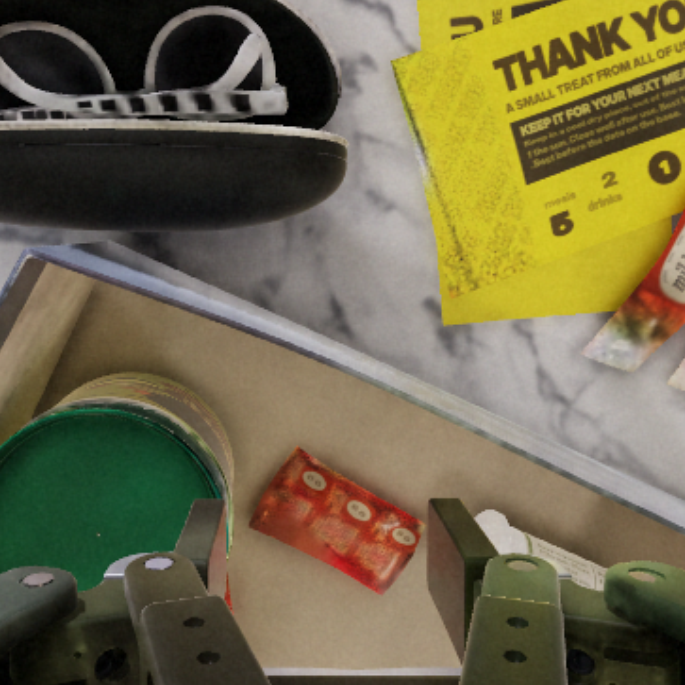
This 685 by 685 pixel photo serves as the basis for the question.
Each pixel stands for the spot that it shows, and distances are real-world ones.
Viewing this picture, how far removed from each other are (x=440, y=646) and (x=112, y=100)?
0.865 ft

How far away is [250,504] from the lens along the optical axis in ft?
1.068

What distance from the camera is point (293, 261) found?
317mm

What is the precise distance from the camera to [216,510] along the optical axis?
6.45 inches

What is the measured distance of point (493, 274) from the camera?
32.6 cm

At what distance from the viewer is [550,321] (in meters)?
0.334

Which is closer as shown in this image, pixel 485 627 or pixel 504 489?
pixel 485 627

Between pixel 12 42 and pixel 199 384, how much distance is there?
0.498 ft

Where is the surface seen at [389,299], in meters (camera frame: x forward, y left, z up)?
(0.324, -0.019, 0.019)

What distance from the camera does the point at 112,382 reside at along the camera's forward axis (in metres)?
0.290

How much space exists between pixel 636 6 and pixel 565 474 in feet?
0.697

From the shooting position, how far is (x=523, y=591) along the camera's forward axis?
123 millimetres

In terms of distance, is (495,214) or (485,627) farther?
(495,214)

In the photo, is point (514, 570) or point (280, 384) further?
point (280, 384)

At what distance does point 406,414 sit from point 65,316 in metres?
0.145

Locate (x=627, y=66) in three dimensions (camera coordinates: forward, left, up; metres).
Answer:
(0.320, -0.119, 0.116)

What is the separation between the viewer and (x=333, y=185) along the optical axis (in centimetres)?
26.6
